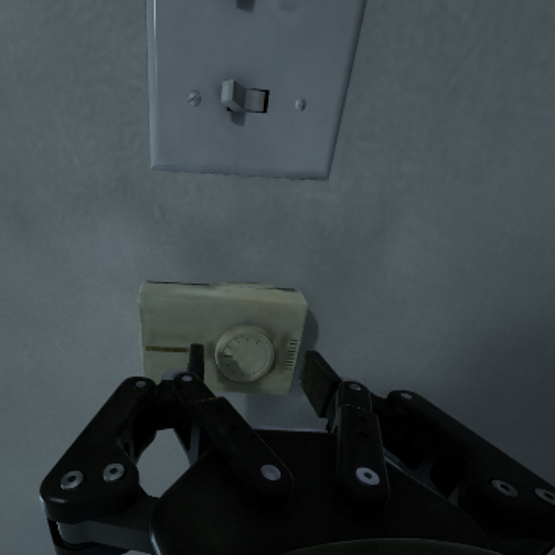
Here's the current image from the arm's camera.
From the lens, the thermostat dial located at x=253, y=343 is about 18.1 cm away.
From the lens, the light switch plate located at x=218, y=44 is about 19.1 cm away.
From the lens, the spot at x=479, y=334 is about 28.0 cm away.
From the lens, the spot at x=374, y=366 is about 26.4 cm away.
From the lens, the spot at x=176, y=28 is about 18.4 cm away.
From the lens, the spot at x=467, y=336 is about 27.7 cm away.
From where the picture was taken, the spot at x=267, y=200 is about 21.6 cm away.
